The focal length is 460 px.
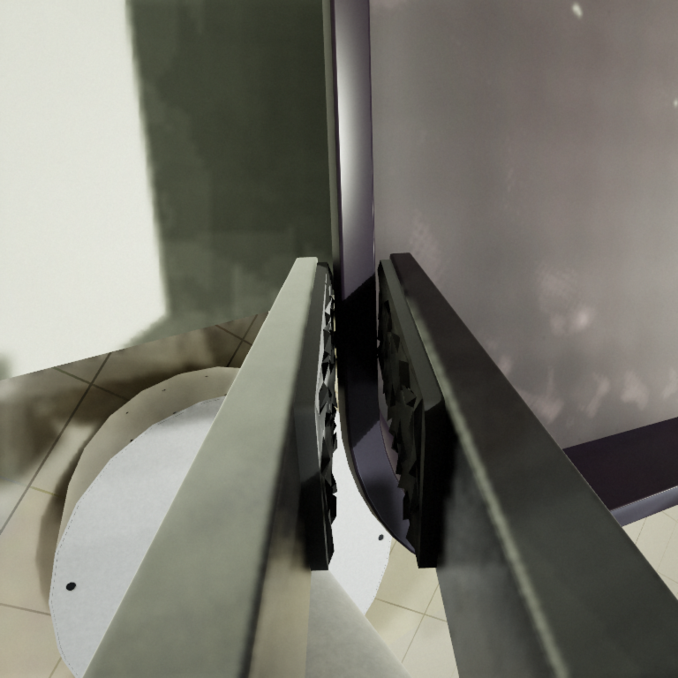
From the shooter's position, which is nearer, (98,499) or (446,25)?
(446,25)

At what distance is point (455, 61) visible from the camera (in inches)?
4.15

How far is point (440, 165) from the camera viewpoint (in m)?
0.11

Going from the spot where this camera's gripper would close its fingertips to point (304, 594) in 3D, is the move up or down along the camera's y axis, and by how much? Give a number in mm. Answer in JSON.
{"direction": "down", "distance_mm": 30}

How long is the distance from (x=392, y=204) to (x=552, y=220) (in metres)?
0.05

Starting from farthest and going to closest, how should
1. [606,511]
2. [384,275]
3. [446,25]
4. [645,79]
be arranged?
[645,79]
[446,25]
[384,275]
[606,511]

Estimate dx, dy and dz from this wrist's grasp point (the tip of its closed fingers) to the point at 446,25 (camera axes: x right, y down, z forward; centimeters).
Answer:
(2.1, -6.5, 0.9)

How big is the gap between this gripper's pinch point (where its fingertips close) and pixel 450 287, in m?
0.03

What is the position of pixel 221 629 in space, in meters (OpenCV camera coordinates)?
(-0.006, 0.015, 0.023)

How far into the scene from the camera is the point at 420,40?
10.1 centimetres

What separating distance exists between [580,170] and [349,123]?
0.265 ft

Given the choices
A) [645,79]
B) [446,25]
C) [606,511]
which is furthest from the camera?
[645,79]

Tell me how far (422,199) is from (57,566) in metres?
0.68

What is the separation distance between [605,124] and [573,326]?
0.183ft

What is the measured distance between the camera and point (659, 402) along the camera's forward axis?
0.516 feet

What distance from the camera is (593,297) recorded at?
0.14 meters

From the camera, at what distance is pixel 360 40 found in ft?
0.25

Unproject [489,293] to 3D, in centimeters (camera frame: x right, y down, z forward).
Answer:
(3.9, -1.2, 12.0)

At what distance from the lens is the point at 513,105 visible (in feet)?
0.37

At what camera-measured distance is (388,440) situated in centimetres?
11.1

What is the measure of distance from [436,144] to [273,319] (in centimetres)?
7.0

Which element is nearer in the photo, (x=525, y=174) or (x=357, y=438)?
(x=357, y=438)

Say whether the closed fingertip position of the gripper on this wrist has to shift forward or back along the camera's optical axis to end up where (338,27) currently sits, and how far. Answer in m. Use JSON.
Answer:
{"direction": "back", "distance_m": 0.020}

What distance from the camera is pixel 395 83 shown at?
0.330 ft

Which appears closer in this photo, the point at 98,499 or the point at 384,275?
the point at 384,275

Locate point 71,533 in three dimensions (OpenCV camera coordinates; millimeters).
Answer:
(-335, 244, 580)

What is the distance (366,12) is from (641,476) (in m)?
0.14
